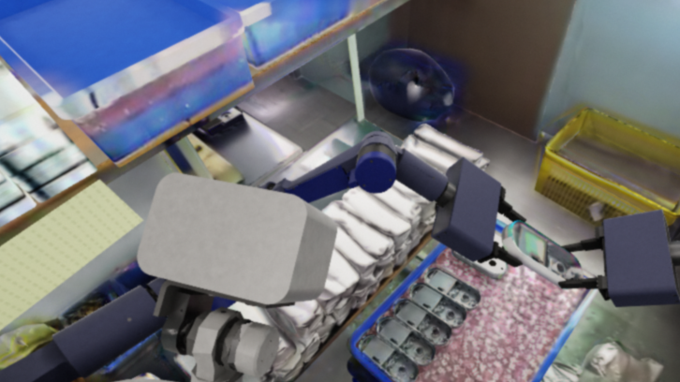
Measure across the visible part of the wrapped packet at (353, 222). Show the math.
Real span ≈ 20.4 cm
Opposite edges: (331, 202), (391, 257)
Apparent span = √((391 - 331)² + (257 - 202)²) = 81 px
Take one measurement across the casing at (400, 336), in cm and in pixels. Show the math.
Real span ≈ 17.9 cm
Opposite edges: (378, 320), (433, 360)
Apparent span = √((433 - 378)² + (360 - 320)²) = 68 px
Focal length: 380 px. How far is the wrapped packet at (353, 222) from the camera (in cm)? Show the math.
Depth = focal length · real span / apparent span = 380 · 20.4 / 81 = 95.7 cm
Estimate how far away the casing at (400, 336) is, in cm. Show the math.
Depth = focal length · real span / apparent span = 380 · 17.9 / 68 = 100.0 cm
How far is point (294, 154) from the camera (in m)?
1.300
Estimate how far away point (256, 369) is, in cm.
24.6
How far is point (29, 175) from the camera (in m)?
0.510
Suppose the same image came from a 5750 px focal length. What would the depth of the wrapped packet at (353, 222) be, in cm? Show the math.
Depth = focal length · real span / apparent span = 5750 · 20.4 / 81 = 1448.1 cm
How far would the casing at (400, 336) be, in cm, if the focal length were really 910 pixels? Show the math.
Depth = focal length · real span / apparent span = 910 · 17.9 / 68 = 239.5 cm
